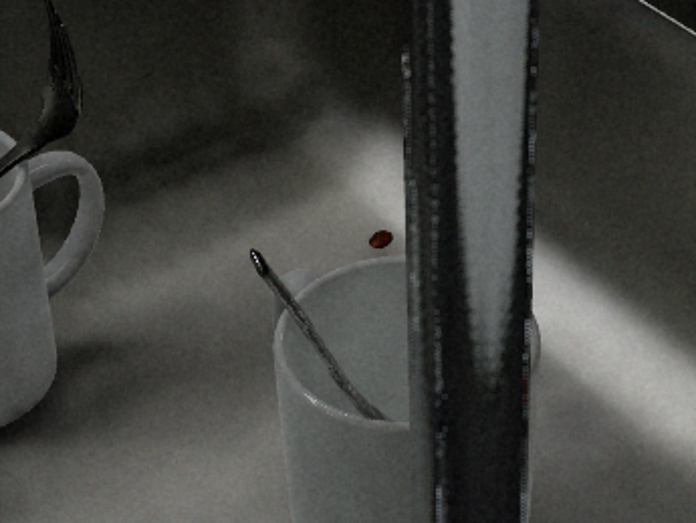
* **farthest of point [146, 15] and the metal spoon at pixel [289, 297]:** point [146, 15]
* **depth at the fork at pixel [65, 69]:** 69.9 cm
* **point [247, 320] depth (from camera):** 79.4 cm
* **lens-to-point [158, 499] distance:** 72.6 cm
